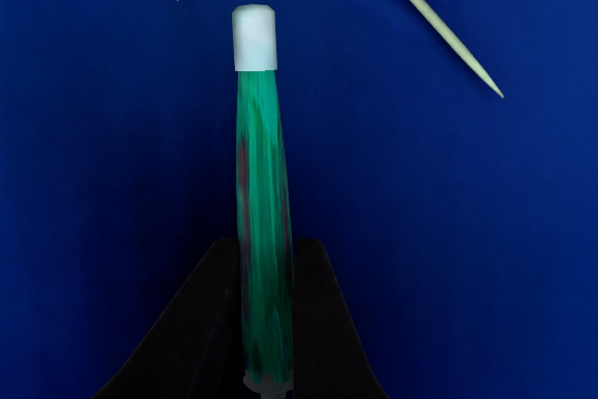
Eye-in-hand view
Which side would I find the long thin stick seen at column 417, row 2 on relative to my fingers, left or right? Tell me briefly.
Right for the long thin stick seen at column 417, row 2.

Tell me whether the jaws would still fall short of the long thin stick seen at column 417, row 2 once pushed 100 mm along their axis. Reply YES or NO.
NO

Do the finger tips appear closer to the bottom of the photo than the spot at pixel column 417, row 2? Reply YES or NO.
YES.

